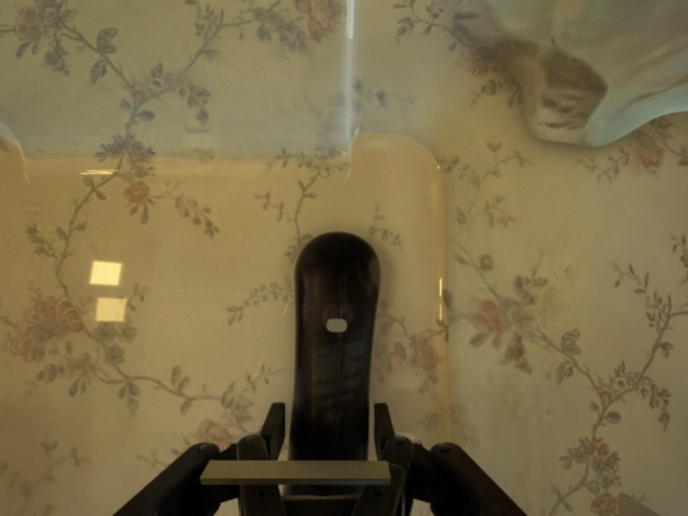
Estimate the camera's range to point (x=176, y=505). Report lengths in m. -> 0.121 metres.
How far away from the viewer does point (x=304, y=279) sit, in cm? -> I'd say 18.8 centimetres.
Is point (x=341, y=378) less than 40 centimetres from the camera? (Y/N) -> Y
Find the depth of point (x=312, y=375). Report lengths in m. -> Somewhere near 0.181 metres.
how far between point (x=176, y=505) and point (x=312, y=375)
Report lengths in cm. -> Somewhere around 7.8 centimetres.
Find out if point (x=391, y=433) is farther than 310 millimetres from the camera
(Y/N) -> N
